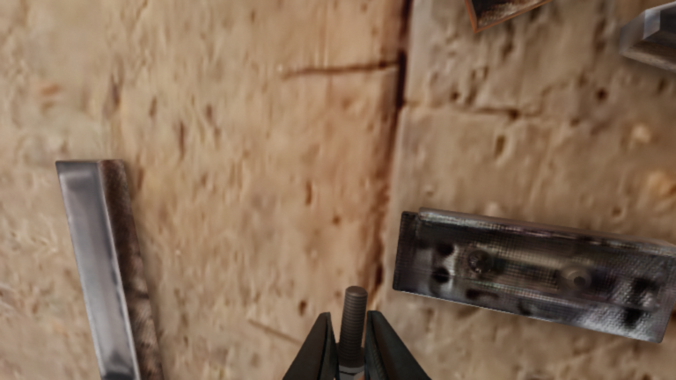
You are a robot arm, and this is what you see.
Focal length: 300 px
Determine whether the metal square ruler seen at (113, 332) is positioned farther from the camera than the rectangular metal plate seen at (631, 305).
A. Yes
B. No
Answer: A.
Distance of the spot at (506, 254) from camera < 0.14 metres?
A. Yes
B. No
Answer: A.
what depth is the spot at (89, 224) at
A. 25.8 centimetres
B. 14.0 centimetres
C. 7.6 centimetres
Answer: B.
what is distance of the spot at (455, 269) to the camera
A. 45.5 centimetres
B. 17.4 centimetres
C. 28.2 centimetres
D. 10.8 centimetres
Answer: D.
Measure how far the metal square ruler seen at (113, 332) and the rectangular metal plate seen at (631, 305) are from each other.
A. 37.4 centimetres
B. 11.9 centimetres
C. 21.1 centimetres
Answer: C.
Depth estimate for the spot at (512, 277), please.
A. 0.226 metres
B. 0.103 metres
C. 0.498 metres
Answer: B.
